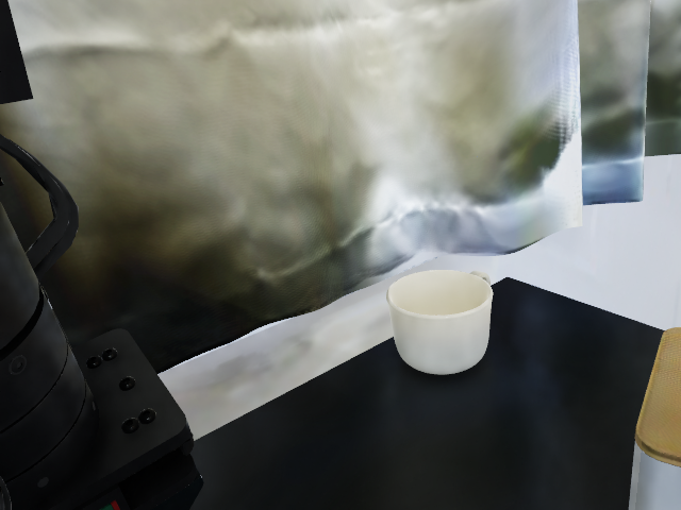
The camera is separated from the cream cup at (444,325) by 46.2 cm.
The depth of pixel (651,418) is 29.2 cm.
Along the optical axis, pixel (162,392) is offset behind pixel (21,322) by 5.3 cm.
When pixel (676,339) and pixel (36,429) are compared by distance to the camera, the closer is pixel (36,429).
From where the picture was taken, pixel (51,245) is about 20.5 cm away.
In camera coordinates, pixel (177,445) has a depth of 19.6 cm.
The direct distance between pixel (36,429) and the cream cup at (444,325) works out to 34.1 cm.
